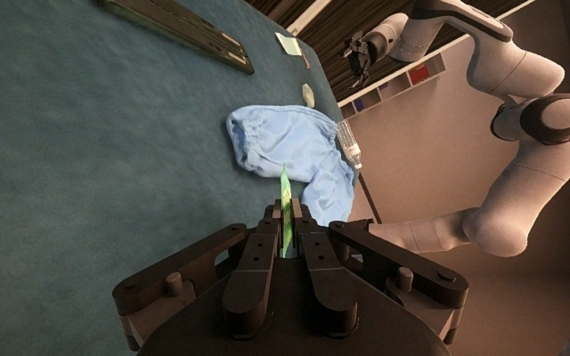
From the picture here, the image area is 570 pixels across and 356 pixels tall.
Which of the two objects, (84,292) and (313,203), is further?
(313,203)

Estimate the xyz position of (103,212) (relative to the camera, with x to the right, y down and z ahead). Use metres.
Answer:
(-0.152, 0.029, 0.159)

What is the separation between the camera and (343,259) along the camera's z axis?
10.5 centimetres

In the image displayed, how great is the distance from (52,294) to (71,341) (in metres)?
0.034

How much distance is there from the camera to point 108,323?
0.142 metres

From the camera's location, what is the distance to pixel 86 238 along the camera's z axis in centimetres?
14.7

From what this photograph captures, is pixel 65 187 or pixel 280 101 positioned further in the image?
pixel 280 101

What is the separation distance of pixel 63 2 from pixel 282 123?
1.036ft

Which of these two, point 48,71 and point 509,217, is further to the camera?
point 509,217

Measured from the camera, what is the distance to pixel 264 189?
0.336 m

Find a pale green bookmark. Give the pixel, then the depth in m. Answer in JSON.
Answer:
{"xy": [292, 49], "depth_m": 0.714}

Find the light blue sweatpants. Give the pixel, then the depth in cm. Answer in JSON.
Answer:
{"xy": [329, 180], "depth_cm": 52.7}

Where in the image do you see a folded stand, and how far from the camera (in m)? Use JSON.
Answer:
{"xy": [163, 12], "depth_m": 0.254}

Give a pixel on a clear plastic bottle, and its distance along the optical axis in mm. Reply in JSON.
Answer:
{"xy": [352, 151], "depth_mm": 823}

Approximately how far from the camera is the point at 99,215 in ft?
0.512

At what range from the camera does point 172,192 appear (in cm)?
20.8

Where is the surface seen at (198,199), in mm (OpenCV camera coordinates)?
(-106, 27, 229)

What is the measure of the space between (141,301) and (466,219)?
83.3 centimetres

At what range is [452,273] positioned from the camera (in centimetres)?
6.8

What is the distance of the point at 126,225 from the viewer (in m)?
0.168

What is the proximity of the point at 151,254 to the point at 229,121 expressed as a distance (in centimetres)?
20.0
